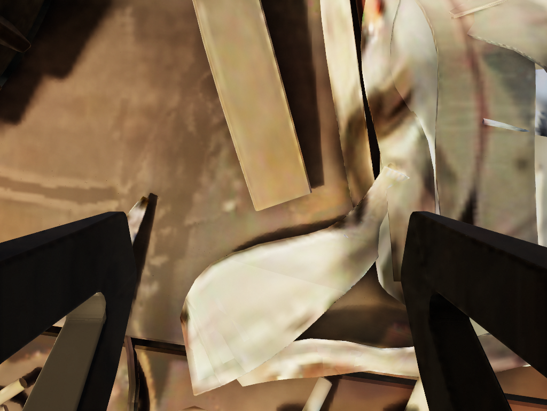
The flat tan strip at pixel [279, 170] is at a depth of 5.8 in.
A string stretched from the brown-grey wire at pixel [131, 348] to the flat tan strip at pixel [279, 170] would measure 3.2 in.
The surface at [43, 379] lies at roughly 2.5 in from the camera.
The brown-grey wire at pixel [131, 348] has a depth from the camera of 6.3 in.
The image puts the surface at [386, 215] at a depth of 5.5 in.
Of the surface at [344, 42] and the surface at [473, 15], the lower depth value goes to the surface at [473, 15].
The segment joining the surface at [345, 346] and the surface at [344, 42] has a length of 3.8 in.
